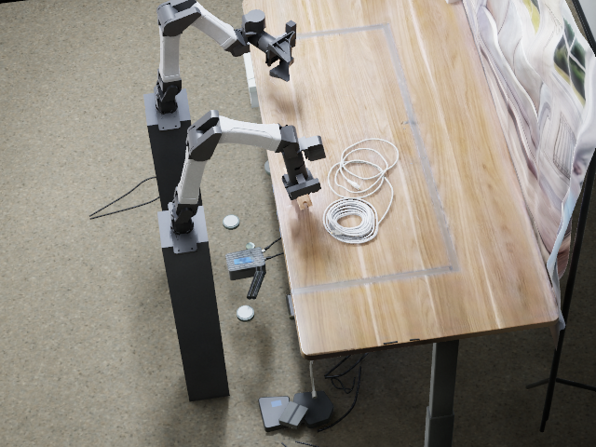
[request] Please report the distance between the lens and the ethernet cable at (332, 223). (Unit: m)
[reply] 4.25 m
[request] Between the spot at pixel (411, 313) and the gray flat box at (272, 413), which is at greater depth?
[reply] The gray flat box at (272, 413)
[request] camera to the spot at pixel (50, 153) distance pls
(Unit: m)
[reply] 5.69 m
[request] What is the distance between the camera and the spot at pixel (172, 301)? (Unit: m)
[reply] 4.48 m
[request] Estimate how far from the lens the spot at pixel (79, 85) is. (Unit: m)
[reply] 5.92 m
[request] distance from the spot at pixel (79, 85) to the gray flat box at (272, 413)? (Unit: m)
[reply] 1.80 m
